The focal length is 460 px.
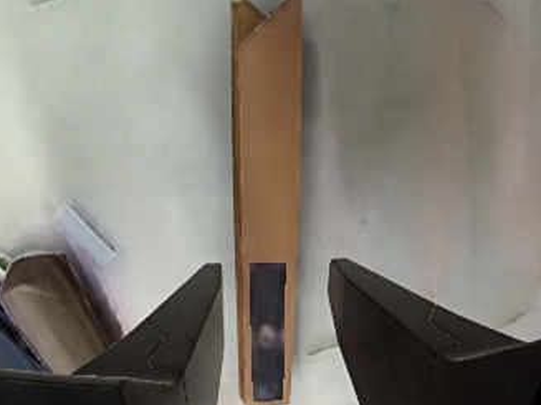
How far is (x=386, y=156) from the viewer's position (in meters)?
0.141

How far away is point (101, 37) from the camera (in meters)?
0.119

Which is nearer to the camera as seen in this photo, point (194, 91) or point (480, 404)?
point (480, 404)

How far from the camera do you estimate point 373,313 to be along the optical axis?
8.2 centimetres

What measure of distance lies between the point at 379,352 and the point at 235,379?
0.331ft

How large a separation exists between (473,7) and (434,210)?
6.9 centimetres

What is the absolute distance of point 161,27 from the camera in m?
0.120

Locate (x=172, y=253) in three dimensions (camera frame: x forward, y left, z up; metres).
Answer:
(0.145, 0.032, -0.017)

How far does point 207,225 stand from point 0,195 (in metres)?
0.070

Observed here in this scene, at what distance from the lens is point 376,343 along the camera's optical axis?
81 millimetres

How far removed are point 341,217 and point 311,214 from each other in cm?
1.0

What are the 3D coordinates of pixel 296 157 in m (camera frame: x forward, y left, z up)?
(0.120, -0.007, 0.012)

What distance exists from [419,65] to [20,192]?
133 millimetres

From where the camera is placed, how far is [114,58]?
0.399ft

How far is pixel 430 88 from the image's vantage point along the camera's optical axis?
134mm

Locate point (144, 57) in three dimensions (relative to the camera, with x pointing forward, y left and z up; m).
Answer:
(0.122, 0.036, 0.042)

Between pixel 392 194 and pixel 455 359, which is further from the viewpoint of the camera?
pixel 392 194

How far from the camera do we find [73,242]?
140 millimetres

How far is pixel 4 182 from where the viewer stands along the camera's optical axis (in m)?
0.130
